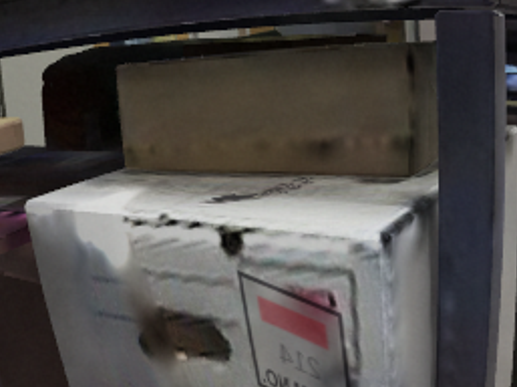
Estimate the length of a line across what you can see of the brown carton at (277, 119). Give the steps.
Physical size: about 9.8 cm
Endpoints: (275, 48), (280, 173)
Apparent size = sqrt((280 - 275)^2 + (173 - 48)^2) = 125 px
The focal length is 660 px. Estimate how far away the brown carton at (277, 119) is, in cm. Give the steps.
Depth = focal length * physical size / apparent size = 660 * 9.8 / 125 = 51.7 cm
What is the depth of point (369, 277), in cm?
37.2
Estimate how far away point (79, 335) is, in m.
0.539
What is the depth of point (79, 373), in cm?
56.1
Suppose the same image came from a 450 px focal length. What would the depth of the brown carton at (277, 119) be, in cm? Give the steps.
Depth = focal length * physical size / apparent size = 450 * 9.8 / 125 = 35.3 cm
